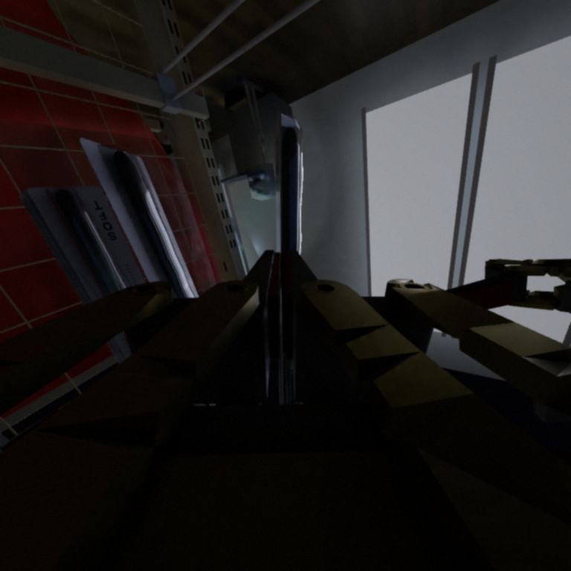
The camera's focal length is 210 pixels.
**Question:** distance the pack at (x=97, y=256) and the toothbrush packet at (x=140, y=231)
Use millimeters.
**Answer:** 116

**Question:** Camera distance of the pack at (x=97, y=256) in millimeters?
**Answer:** 204

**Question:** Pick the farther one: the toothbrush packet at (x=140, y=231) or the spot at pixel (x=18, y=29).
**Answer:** spot at pixel (x=18, y=29)

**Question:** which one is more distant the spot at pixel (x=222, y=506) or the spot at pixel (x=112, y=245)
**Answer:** spot at pixel (x=112, y=245)

